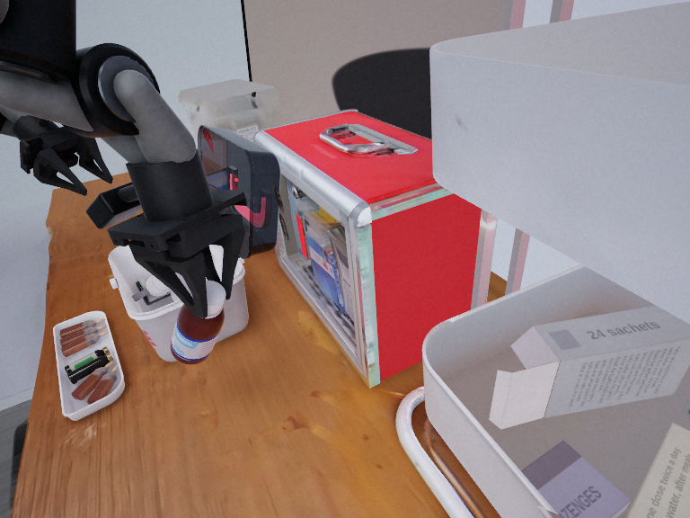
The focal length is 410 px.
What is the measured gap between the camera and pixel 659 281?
0.163 meters

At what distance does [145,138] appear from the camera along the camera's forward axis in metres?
0.293

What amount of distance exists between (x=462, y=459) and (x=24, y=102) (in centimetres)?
42.7

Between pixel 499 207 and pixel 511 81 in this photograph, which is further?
pixel 499 207

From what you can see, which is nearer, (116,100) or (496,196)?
(496,196)

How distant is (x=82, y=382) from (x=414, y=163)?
0.517 meters

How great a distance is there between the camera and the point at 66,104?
25.7cm

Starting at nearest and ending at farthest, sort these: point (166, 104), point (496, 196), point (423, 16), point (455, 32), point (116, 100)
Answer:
point (496, 196) → point (116, 100) → point (166, 104) → point (455, 32) → point (423, 16)

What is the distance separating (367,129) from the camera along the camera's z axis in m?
0.585

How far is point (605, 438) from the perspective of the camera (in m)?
0.393

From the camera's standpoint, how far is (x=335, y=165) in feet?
1.596

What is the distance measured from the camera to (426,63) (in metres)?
0.627

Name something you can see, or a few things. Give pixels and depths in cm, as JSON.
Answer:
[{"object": "medicine carton", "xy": [621, 357], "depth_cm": 38.0}, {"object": "blue carton", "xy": [332, 290], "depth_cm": 60.6}, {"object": "brown vial", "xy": [102, 388], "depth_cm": 53.9}, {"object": "brown bottle", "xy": [195, 337], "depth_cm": 40.7}]

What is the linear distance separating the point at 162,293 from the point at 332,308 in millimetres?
280

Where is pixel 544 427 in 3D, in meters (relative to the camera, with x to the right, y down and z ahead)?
(0.197, 0.167, 0.407)

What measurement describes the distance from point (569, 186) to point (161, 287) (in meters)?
0.630

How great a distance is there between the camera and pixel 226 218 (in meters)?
0.363

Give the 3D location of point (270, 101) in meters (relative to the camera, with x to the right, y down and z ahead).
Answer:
(-0.204, -0.434, 1.135)
